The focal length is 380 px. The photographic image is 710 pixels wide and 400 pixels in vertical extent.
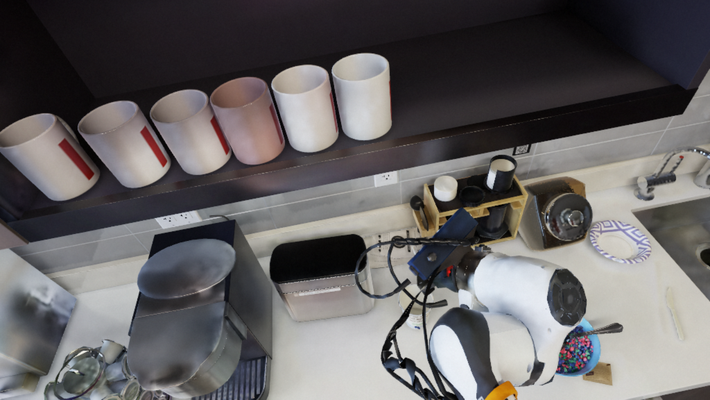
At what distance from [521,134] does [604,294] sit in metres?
0.710

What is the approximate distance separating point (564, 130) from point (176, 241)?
829 mm

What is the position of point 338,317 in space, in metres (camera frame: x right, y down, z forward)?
(-0.048, 0.329, 1.067)

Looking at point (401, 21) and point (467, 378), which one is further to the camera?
point (401, 21)

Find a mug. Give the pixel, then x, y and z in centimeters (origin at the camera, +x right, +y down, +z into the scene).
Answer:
(197,117), at (-20.9, -10.9, 50.6)

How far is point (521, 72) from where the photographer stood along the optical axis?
64.8cm

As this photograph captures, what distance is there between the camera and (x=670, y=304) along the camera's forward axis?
0.980 m

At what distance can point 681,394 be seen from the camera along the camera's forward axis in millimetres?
945

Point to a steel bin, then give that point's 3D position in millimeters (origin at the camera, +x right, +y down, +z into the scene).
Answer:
(327, 265), at (-67, 160, 929)

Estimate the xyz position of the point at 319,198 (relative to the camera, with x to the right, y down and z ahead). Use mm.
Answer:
(-102, -5, 1111)

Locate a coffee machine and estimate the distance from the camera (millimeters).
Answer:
(196,325), 744 millimeters

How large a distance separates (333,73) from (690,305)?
109.1 cm

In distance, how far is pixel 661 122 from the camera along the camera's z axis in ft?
3.611

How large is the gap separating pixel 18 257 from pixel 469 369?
3.925 ft

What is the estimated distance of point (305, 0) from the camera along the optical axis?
0.700 m

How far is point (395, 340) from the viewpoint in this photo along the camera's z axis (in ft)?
2.000

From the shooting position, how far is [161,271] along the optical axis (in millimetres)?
828

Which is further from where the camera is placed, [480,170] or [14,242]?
[480,170]

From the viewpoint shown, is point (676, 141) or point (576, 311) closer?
point (576, 311)

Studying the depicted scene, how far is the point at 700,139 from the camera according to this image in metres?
1.180
